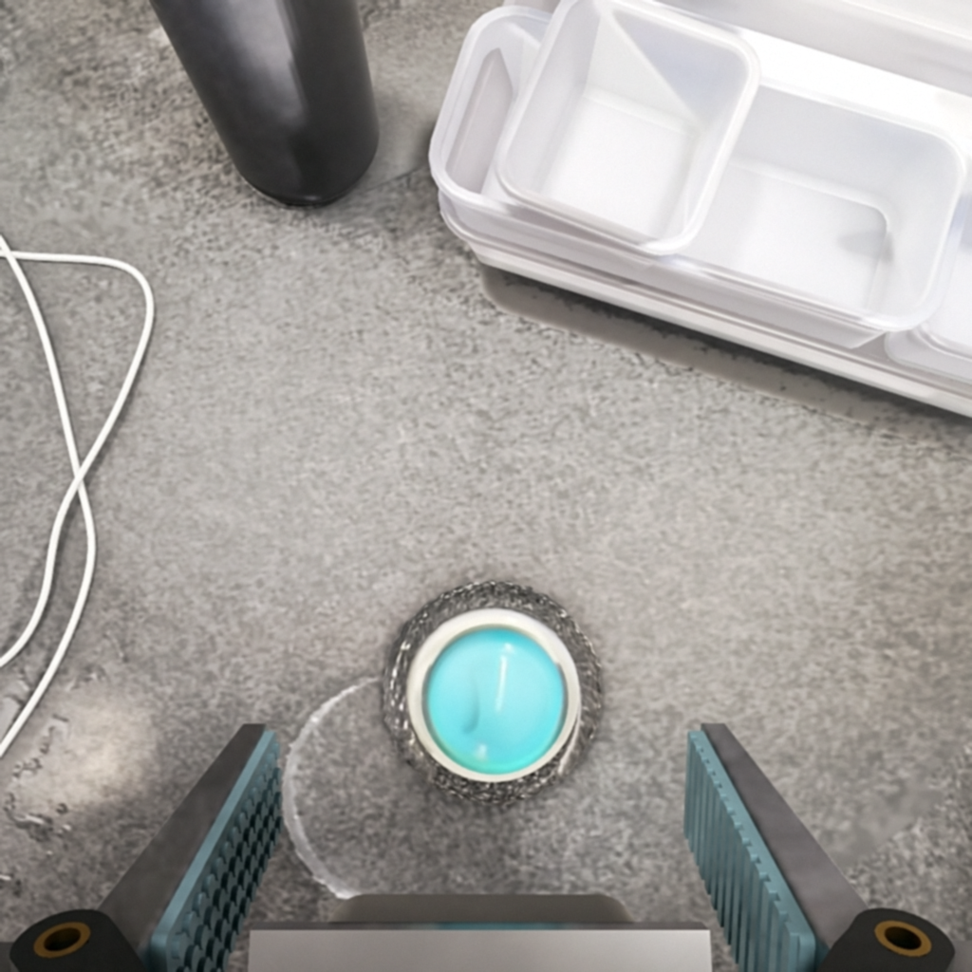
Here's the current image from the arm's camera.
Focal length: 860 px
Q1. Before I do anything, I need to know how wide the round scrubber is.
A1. Roughly 8.7 cm

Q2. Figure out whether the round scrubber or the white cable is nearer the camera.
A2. The round scrubber

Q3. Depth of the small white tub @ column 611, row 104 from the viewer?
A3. Roughly 35.0 cm

